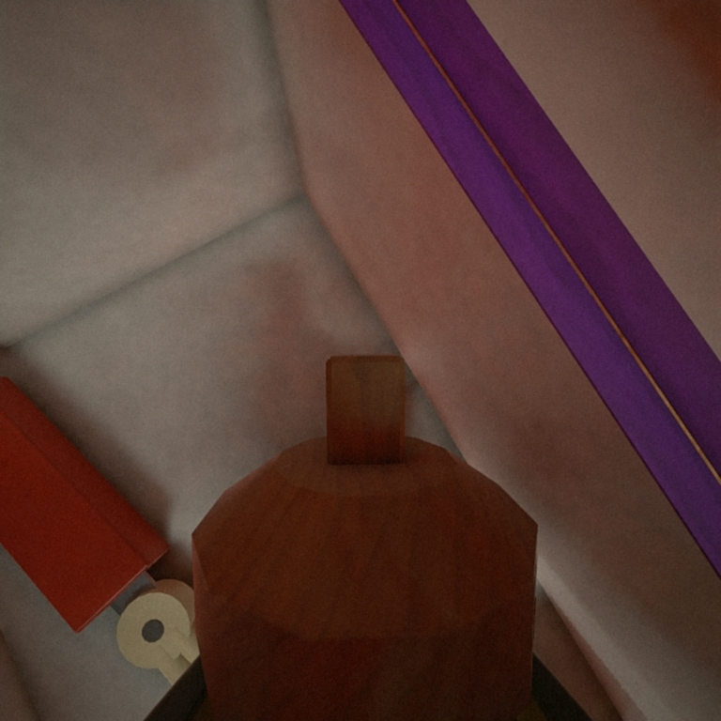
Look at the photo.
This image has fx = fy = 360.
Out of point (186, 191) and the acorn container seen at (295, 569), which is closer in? the acorn container seen at (295, 569)
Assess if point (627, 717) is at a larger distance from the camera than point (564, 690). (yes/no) yes
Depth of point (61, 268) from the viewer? about 10.3 centimeters
